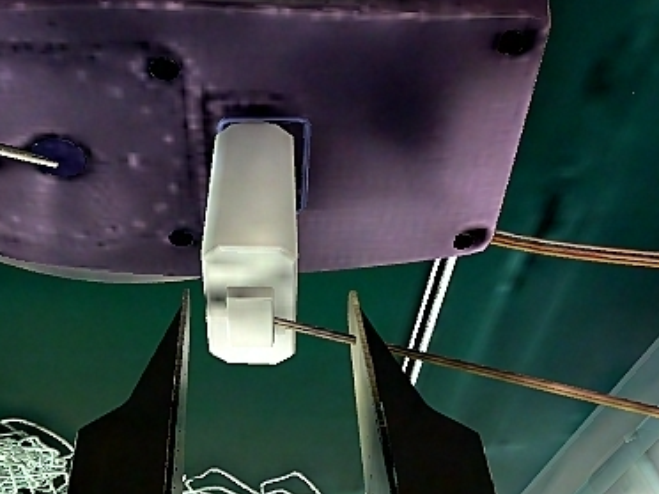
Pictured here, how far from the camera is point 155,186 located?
6.77 inches

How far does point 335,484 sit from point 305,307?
99 mm

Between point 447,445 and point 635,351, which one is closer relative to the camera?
point 447,445

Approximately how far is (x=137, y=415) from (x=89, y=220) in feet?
0.230

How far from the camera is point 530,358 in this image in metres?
0.276

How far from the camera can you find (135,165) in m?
0.168

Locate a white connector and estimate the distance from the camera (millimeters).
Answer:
(241,305), 143 millimeters

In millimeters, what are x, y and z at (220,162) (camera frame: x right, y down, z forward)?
(-17, -13, 149)

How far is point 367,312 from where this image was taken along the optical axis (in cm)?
25.2

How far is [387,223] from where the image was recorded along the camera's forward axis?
0.604ft

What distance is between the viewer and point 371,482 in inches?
5.03

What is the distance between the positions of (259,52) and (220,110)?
0.046 feet

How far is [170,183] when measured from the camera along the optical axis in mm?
171

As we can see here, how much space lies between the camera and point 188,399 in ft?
0.907

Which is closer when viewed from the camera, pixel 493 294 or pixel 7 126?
pixel 7 126

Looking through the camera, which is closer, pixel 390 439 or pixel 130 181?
pixel 390 439

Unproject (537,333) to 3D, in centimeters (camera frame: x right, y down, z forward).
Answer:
(5.5, 2.3, 26.7)
